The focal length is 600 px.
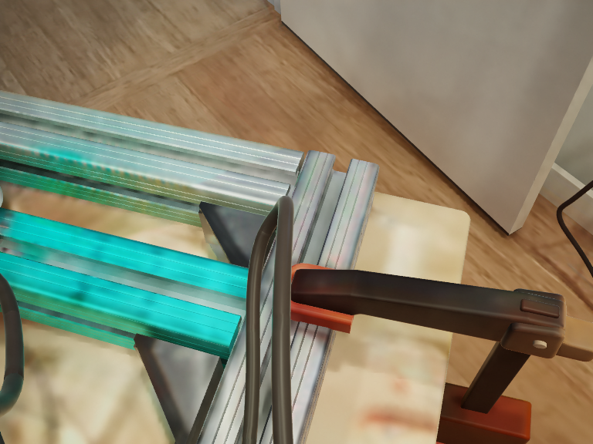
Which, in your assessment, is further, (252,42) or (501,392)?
(252,42)

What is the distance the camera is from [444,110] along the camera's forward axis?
1133 millimetres

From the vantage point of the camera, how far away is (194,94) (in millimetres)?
1435

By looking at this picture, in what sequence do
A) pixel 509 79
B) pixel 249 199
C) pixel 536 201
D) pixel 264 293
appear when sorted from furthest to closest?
1. pixel 536 201
2. pixel 509 79
3. pixel 249 199
4. pixel 264 293

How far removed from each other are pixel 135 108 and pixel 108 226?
45.38 inches

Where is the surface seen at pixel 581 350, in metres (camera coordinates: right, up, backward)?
(0.105, -0.048, -0.222)

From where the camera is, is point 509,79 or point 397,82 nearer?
point 509,79

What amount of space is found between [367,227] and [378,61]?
989 mm

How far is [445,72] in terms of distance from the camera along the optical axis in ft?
3.525

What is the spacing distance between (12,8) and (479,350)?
150.0 centimetres

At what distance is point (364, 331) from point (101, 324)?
0.122 metres

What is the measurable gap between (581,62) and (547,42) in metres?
0.058

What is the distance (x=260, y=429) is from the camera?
0.238 meters

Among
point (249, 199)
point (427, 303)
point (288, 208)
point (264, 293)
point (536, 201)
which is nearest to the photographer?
point (288, 208)

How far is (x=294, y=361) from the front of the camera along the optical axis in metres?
0.241

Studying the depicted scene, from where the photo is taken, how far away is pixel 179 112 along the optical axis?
1401mm

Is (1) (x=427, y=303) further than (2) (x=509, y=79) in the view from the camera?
No

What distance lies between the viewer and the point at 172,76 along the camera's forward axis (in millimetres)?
1474

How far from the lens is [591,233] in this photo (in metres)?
1.170

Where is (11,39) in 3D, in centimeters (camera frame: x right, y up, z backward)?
(-75.1, 48.0, -157.7)

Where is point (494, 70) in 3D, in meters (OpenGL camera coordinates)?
(0.320, 0.245, -0.968)

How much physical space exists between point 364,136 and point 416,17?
0.326 metres

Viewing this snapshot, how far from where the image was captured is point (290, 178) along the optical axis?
31.0 centimetres
